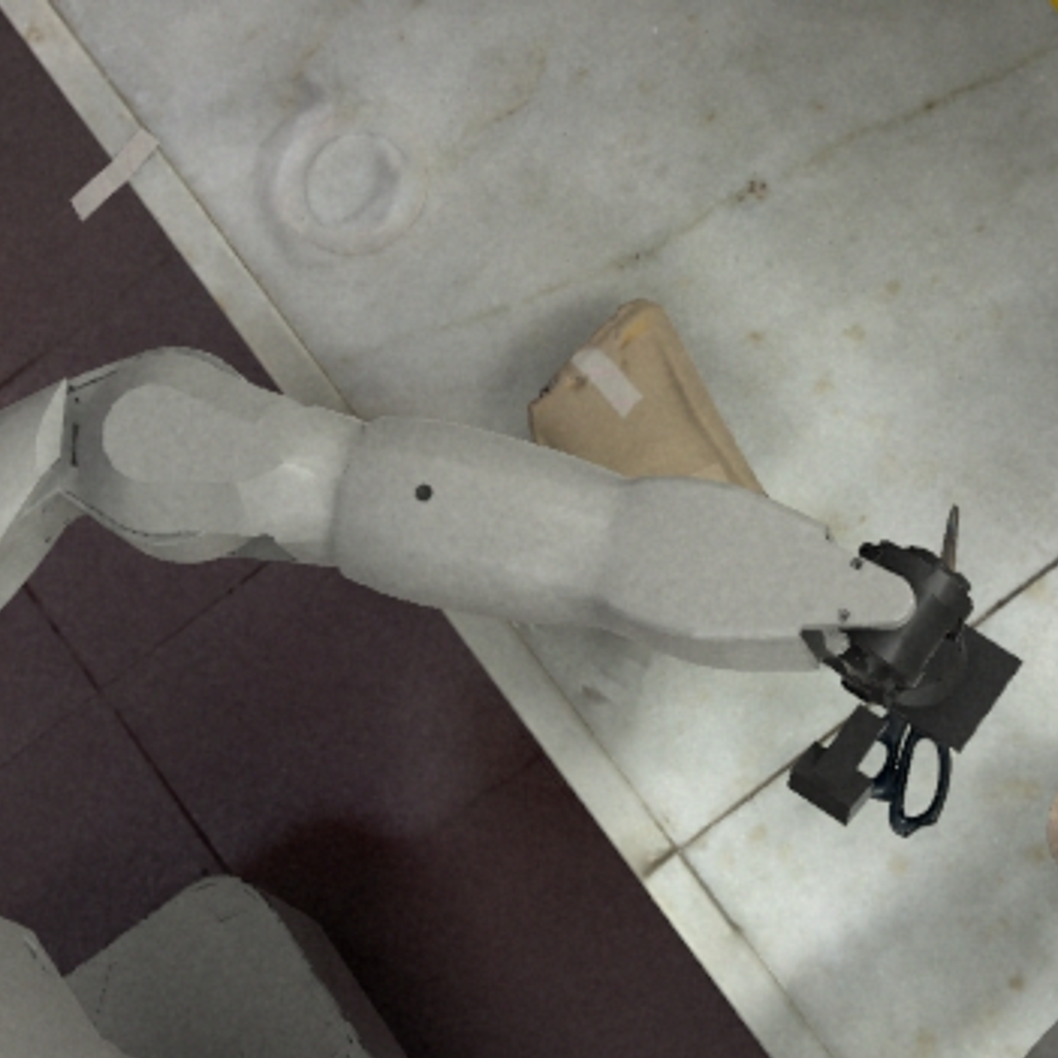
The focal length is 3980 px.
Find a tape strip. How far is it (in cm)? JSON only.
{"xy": [85, 203], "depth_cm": 275.2}
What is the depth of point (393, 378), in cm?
266.4
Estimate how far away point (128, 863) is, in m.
3.589
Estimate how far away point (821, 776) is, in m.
2.307
